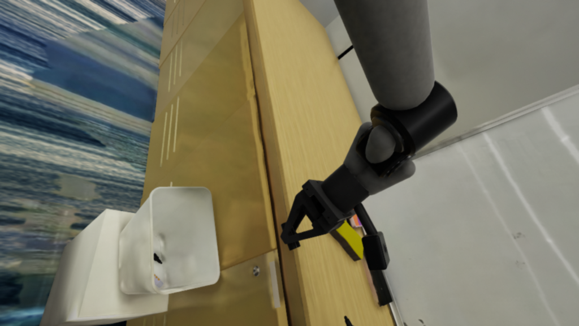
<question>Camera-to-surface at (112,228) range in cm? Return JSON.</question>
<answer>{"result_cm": 65.2}</answer>
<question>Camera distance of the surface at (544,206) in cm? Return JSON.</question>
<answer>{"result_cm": 50.0}</answer>
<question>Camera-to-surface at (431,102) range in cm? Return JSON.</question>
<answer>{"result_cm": 23.5}</answer>
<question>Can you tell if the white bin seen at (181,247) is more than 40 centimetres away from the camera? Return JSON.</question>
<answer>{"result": true}</answer>
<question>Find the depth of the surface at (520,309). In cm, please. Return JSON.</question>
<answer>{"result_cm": 48.3}</answer>
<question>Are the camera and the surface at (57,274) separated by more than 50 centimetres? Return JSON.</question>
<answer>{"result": true}</answer>
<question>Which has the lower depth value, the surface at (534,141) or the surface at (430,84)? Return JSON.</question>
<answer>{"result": "surface at (430,84)"}</answer>
